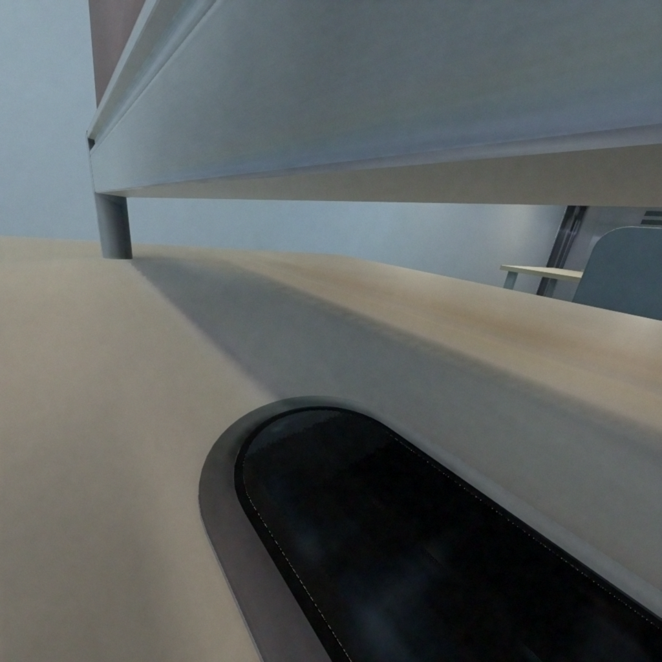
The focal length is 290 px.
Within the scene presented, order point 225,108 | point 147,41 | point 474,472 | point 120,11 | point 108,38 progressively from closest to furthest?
1. point 225,108
2. point 474,472
3. point 147,41
4. point 120,11
5. point 108,38

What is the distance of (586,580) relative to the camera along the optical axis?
0.063 m

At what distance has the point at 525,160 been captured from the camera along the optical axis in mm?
28

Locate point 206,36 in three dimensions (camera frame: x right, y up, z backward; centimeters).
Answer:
(-3.0, 7.2, -7.0)

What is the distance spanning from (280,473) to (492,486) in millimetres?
62

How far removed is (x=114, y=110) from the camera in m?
0.203

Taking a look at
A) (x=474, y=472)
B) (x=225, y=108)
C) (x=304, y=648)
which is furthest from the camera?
(x=474, y=472)

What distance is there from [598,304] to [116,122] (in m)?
1.289

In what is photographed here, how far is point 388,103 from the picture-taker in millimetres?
36

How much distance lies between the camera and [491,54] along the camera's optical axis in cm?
2.7

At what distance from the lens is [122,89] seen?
16.8 centimetres

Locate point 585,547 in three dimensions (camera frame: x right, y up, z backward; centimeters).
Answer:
(6.2, -5.3, -7.0)

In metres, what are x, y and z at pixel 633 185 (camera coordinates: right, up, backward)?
(0.034, 0.016, -0.032)

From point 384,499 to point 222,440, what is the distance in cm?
5.1

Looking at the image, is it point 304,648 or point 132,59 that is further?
point 132,59

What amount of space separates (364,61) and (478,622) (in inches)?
3.68

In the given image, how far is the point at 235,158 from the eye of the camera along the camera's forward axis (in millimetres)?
67

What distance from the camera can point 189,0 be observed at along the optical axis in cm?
8.8

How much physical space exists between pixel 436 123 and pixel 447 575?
0.080m

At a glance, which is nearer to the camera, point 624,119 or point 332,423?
point 624,119

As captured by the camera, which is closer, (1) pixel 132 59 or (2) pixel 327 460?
(2) pixel 327 460

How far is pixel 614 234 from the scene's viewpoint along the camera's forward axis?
2.987 feet

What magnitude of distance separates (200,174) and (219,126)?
1.8 cm
